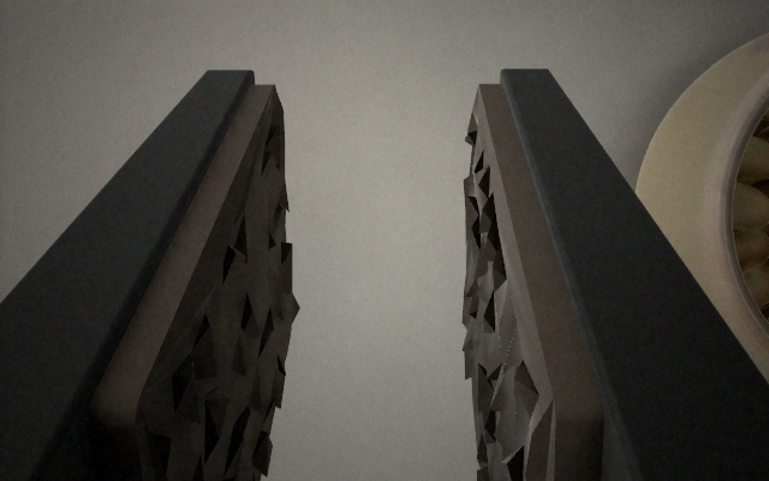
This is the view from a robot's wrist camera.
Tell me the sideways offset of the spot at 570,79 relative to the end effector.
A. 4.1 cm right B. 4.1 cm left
A
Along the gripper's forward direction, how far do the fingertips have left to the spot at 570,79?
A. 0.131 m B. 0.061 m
A
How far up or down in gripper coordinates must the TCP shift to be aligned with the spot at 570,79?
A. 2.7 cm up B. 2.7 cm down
B
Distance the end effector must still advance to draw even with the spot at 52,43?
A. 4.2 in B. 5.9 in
B
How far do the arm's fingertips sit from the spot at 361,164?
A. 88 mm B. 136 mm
B
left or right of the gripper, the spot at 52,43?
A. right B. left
B
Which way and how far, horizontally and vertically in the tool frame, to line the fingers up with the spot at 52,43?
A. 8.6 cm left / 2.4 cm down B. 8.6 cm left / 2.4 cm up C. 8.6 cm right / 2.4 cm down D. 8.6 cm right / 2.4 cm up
A
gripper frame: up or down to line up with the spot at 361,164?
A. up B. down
B
